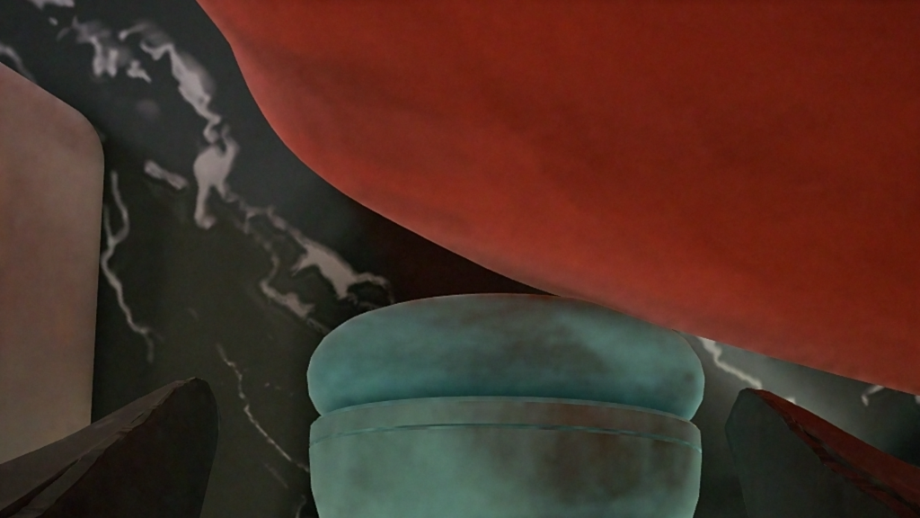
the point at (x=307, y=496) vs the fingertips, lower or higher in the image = lower
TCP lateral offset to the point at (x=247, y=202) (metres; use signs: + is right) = -0.057
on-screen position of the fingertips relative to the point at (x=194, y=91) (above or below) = below
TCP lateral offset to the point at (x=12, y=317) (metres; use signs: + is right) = -0.094
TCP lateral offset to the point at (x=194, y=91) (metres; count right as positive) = -0.072
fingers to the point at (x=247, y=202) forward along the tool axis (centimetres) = 7.8
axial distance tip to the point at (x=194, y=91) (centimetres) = 10.2
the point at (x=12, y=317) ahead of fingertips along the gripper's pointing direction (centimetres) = 2.9
